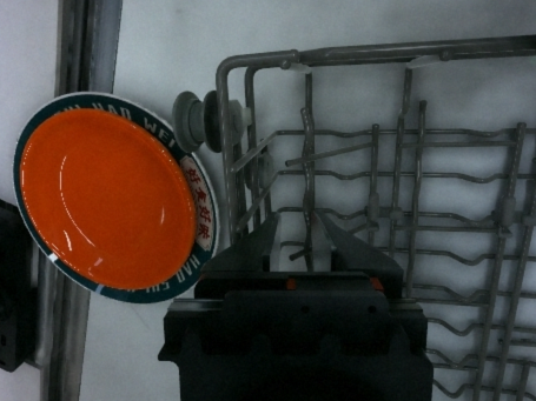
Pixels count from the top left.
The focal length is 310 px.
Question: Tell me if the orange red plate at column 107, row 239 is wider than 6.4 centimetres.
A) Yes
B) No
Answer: A

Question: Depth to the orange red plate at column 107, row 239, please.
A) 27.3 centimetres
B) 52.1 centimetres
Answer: A

